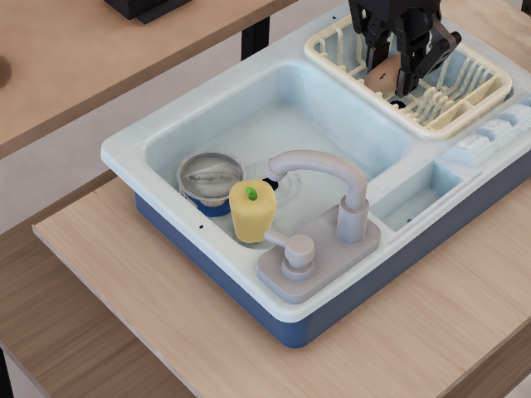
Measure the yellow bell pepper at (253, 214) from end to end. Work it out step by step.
True size ≈ 5.8 cm
Edge pixels: (250, 180), (257, 242)
Size in the image = √((257 - 250)² + (242 - 180)²) = 62 px
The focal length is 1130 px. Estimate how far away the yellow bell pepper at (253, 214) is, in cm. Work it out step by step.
Depth = focal length · true size / size in the image = 1130 · 5.8 / 62 = 105.7 cm
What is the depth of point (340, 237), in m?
0.963
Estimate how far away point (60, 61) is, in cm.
126.9
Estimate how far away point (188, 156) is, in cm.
108.2
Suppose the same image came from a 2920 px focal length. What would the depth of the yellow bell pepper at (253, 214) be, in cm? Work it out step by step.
Depth = focal length · true size / size in the image = 2920 · 5.8 / 62 = 273.2 cm
